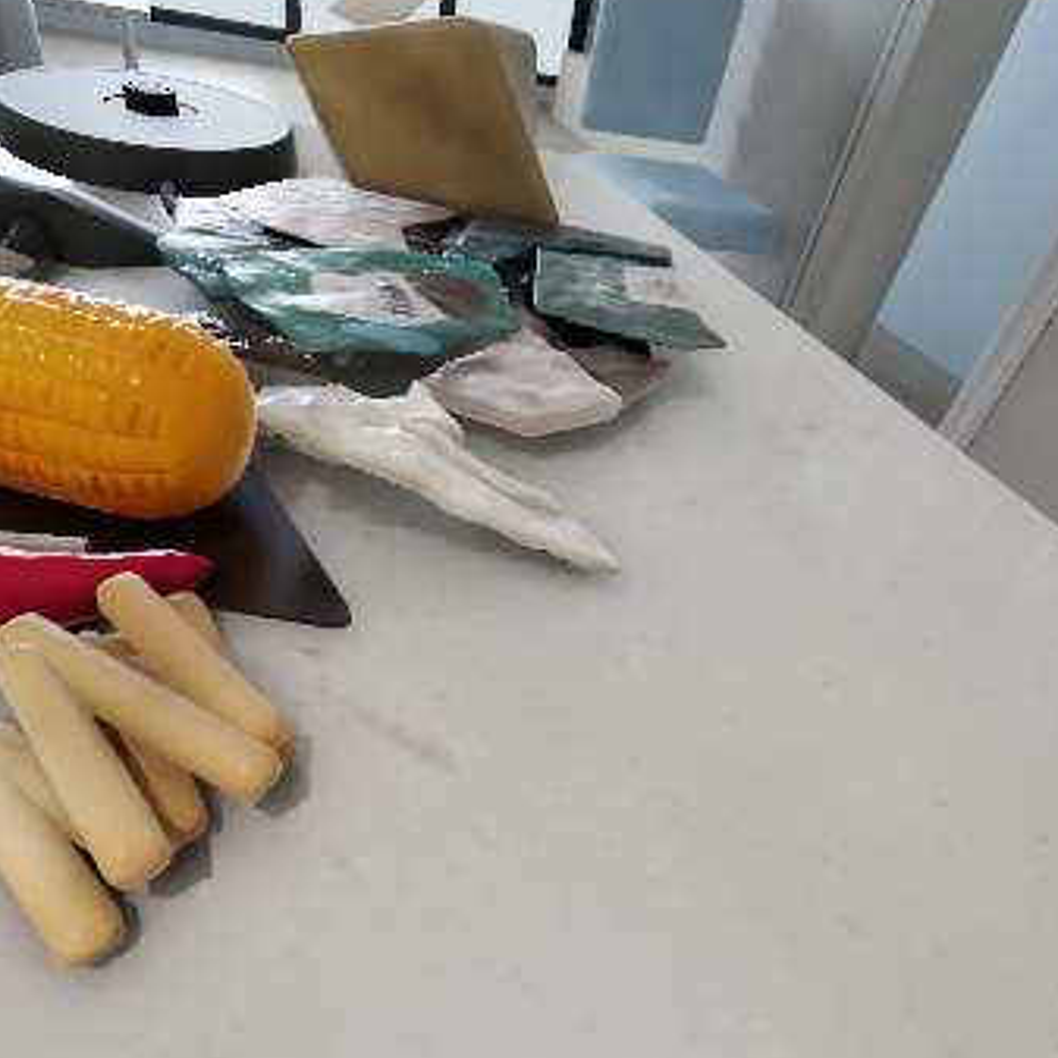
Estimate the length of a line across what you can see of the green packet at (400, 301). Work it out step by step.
Actual size ≈ 9.1 cm
Edge pixels: (238, 301), (507, 301)
Size in the image = 507 - 238 = 269 px
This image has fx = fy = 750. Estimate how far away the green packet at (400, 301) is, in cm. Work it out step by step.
Distance from the camera = focal length × actual size / size in the image = 750 × 9.1 / 269 = 25.4 cm
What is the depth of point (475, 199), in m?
0.36
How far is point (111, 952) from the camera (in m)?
0.12
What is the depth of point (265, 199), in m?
0.30
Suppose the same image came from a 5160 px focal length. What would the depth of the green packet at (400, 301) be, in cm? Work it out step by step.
Distance from the camera = focal length × actual size / size in the image = 5160 × 9.1 / 269 = 174.6 cm
